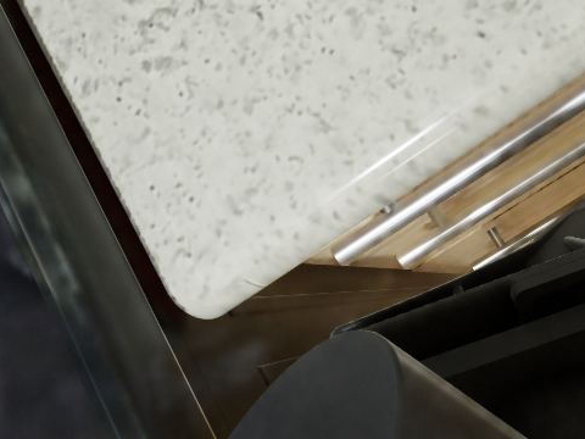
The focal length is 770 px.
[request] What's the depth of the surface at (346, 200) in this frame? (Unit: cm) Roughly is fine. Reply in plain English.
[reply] From the look of it, the surface at (346, 200) is 32 centimetres from the camera.
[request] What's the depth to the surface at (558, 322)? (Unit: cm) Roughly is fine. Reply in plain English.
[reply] Seen from the camera, the surface at (558, 322) lies at a depth of 18 centimetres.
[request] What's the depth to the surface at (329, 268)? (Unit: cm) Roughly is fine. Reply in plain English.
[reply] The surface at (329, 268) sits 58 centimetres from the camera.
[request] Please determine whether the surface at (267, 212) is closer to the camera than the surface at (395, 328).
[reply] no
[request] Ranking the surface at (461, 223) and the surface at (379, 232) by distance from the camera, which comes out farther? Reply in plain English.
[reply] Measured from the camera, the farther of the surface at (461, 223) and the surface at (379, 232) is the surface at (461, 223).
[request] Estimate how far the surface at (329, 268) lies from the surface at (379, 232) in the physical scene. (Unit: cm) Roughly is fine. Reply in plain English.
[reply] The surface at (329, 268) lies at a distance from the surface at (379, 232) of about 21 centimetres.
